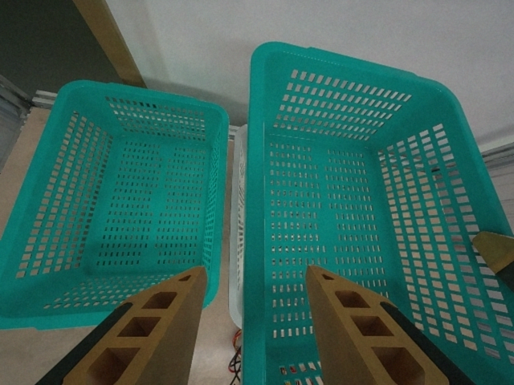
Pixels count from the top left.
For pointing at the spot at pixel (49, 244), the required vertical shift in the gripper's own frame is down.
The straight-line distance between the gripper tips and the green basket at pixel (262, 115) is 11.9cm.
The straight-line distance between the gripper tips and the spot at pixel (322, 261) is 15.6cm.
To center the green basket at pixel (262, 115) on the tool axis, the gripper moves 0.5cm right and 8.0cm up.
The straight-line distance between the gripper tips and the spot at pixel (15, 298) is 32.6cm.
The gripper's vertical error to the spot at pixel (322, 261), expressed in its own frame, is 9.8cm down.
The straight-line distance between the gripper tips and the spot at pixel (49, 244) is 33.2cm.
